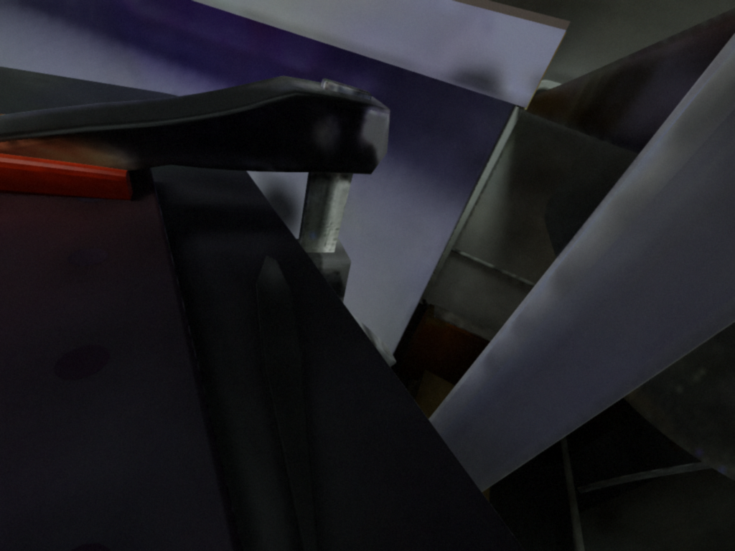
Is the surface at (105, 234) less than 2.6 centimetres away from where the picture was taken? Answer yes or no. No
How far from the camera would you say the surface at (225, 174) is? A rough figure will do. 13 centimetres
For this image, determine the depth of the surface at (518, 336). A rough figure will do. 5 centimetres
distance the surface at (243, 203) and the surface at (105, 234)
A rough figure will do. 5 centimetres
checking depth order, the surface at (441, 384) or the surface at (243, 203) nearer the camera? The surface at (243, 203)
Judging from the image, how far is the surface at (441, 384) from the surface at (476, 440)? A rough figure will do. 84 centimetres
